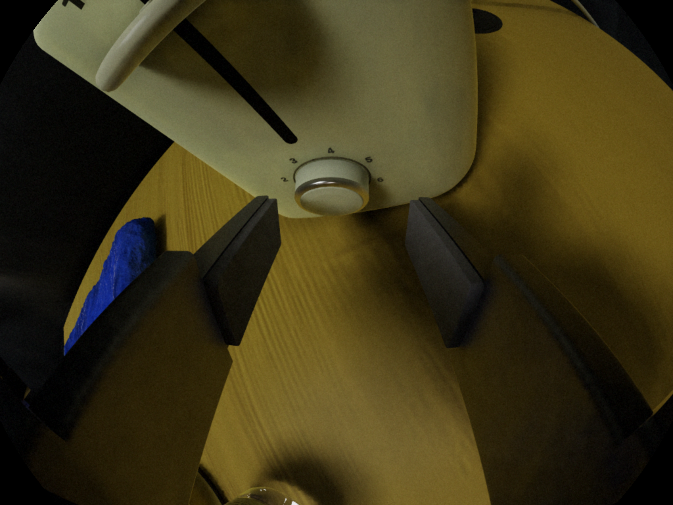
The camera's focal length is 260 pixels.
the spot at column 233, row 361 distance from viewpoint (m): 0.148
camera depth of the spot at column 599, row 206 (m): 0.085
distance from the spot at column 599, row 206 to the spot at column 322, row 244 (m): 0.160
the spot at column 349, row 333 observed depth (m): 0.125
